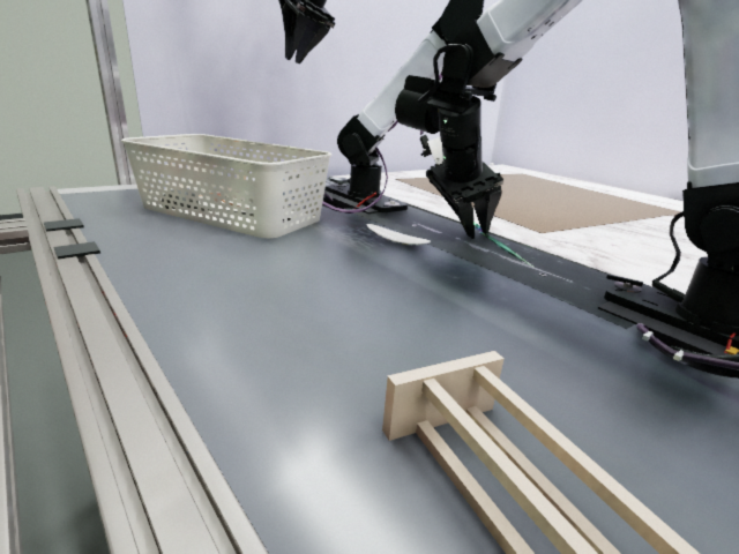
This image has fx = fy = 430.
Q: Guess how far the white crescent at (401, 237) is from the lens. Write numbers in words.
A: Six hundred forty-two millimetres.
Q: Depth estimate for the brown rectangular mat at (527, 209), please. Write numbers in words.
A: Eight hundred ninety-three millimetres.
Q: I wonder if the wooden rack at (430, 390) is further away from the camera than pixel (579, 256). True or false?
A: False.
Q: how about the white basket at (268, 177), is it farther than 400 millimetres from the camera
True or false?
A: True.
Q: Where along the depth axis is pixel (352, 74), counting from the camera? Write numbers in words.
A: One thousand one hundred one millimetres.
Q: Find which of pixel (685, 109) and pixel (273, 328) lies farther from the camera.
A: Pixel (685, 109).
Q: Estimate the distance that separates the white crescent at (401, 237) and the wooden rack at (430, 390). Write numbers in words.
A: Four hundred millimetres.
